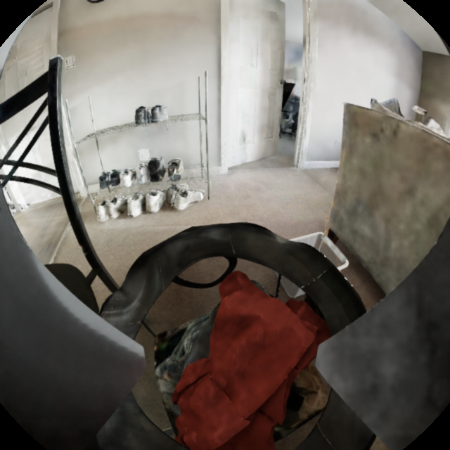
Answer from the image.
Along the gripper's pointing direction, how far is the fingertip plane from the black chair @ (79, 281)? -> ~0.260 m
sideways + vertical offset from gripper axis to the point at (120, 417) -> left 0.107 m, down 0.131 m
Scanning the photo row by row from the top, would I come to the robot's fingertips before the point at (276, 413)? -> yes
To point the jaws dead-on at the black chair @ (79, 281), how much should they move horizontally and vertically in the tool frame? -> left 0.305 m, down 0.039 m
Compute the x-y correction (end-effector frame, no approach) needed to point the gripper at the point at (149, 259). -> left 0.113 m, up 0.024 m
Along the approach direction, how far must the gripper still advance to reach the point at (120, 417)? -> ~0.054 m
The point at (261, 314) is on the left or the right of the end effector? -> right
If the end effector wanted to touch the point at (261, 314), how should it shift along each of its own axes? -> right 0.042 m, down 0.041 m, forward 0.163 m
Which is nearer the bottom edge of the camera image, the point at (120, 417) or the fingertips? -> the point at (120, 417)
